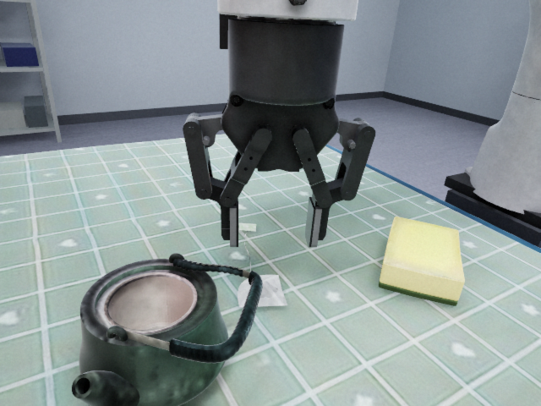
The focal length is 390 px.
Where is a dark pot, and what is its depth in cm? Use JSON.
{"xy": [173, 307], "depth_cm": 28.0}
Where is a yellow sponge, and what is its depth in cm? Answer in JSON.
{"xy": [418, 249], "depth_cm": 37.2}
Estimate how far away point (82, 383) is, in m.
0.199
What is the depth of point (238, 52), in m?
0.239
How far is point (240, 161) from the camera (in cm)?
27.5
